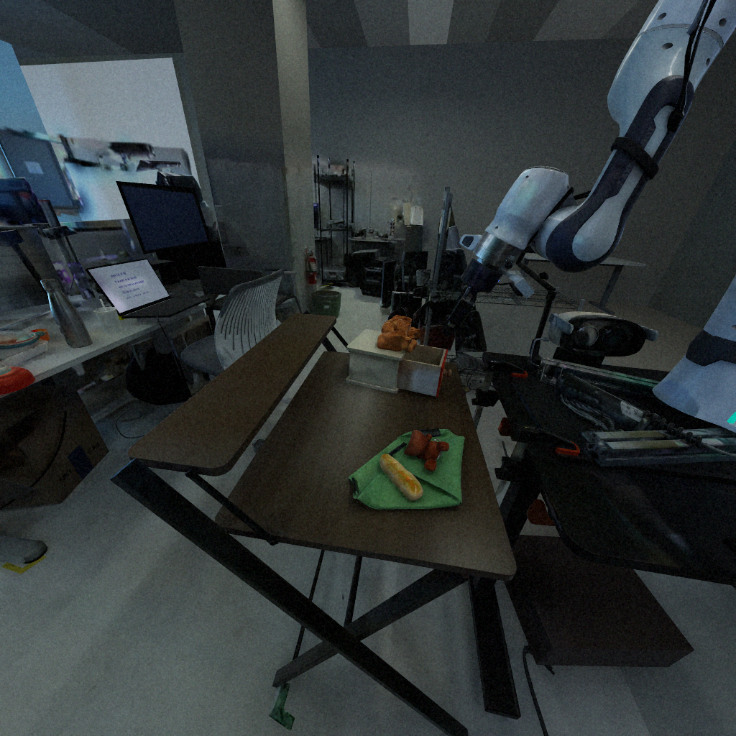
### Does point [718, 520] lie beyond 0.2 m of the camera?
yes

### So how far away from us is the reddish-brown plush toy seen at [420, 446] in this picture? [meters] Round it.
Around 0.52 m.

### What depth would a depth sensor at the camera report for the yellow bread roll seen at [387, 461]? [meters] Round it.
Around 0.50 m.

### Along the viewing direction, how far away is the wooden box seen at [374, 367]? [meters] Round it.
Approximately 0.74 m.

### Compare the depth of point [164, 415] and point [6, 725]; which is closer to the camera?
That would be point [6, 725].

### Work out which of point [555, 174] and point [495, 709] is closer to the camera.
It's point [555, 174].

